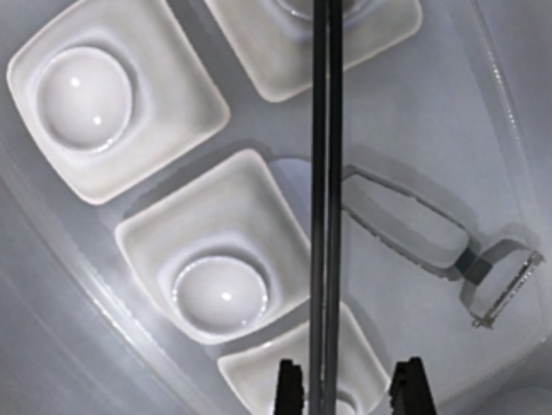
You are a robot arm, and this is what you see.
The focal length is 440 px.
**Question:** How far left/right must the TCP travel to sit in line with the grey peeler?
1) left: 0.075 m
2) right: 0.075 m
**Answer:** 2

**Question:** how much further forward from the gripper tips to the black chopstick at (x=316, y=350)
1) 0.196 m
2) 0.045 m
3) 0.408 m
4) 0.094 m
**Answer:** 2

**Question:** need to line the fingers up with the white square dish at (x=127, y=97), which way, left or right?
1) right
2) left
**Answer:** 2

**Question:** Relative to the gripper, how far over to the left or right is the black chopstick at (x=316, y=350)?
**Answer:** left: 0.008 m

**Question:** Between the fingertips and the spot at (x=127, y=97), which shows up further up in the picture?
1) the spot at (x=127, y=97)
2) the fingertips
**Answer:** 1

